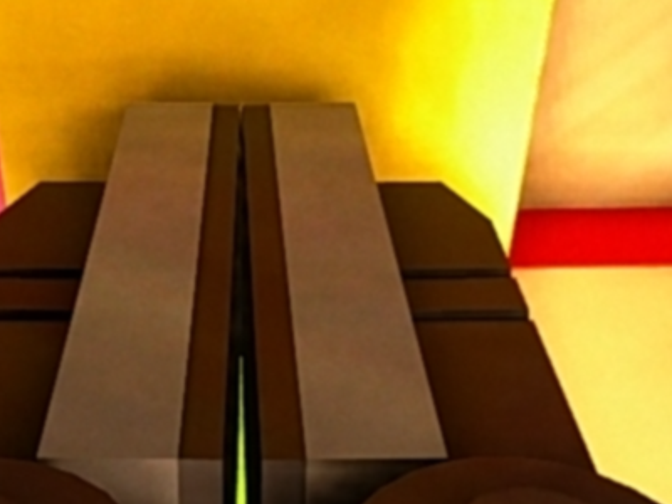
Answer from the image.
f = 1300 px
Can you estimate how far the surface at (412, 276) is from the surface at (128, 115)? Use a full sentence. The distance from the surface at (128, 115) to the surface at (412, 276) is 0.8 in.
How far away from the viewer does the surface at (452, 123) sit? Use a full sentence. The camera is separated from the surface at (452, 123) by 3.2 in.
Which lies at the greater depth: the surface at (546, 172) or the surface at (412, 276)? Use a full sentence. Between the surface at (546, 172) and the surface at (412, 276), the more distant from the lens is the surface at (546, 172).
How far away from the viewer does the surface at (335, 36) sit? Use a full sentence. In this image, the depth of the surface at (335, 36) is roughly 3.0 in.
What's the camera depth reading for the surface at (128, 64)? Use a full sentence. The surface at (128, 64) is at a depth of 3.0 in.
What's the z-distance of the surface at (128, 115) from the camera? Use a full sentence. From where the picture was taken, the surface at (128, 115) is about 2.9 in away.
I'd like the distance from the camera to the surface at (274, 276). Use a full sentence. The depth of the surface at (274, 276) is 2.3 in.
